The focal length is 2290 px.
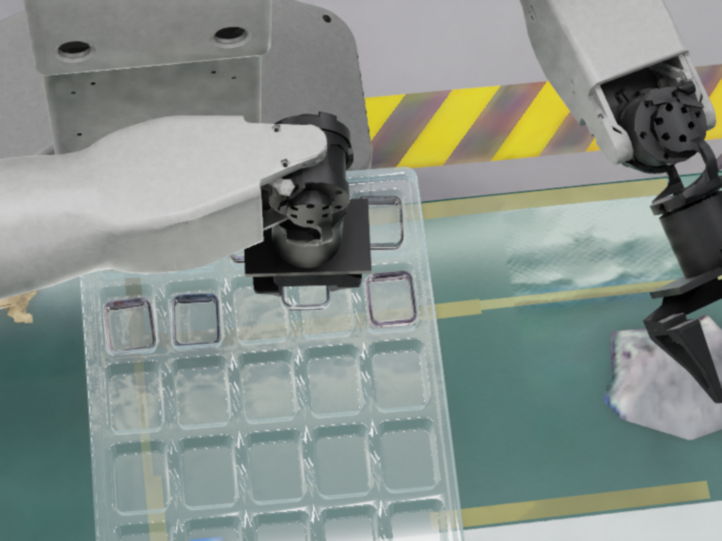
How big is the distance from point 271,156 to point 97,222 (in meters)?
0.137

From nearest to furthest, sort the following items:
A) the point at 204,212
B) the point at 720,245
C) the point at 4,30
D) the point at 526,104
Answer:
1. the point at 204,212
2. the point at 720,245
3. the point at 4,30
4. the point at 526,104

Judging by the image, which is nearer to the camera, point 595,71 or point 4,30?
point 595,71

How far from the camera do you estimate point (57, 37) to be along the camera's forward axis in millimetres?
1725

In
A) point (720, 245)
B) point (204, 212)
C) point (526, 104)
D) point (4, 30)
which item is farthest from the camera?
point (526, 104)

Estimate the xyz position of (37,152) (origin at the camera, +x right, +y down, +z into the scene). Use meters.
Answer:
(-0.347, -0.127, 2.453)

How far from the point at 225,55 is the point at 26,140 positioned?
0.727 meters

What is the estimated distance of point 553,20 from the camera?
184.6 cm

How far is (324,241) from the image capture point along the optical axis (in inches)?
69.39

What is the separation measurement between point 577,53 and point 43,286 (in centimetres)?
46.6

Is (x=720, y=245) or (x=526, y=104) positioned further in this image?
(x=526, y=104)

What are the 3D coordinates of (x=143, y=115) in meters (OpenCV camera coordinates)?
(-0.189, -0.135, 1.982)

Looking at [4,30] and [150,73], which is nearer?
[150,73]

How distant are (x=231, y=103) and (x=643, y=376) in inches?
16.82

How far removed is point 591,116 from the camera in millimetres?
1842

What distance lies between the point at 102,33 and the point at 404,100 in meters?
1.279

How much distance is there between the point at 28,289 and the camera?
1.707 metres

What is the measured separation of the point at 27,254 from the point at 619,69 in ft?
1.634

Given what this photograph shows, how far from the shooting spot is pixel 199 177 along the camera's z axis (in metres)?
1.688

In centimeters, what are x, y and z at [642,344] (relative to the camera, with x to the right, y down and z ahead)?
(24.6, 6.4, 199.5)

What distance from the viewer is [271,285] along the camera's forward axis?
6.119 feet

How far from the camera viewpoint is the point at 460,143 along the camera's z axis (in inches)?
116.53

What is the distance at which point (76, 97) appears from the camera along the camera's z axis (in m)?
1.937
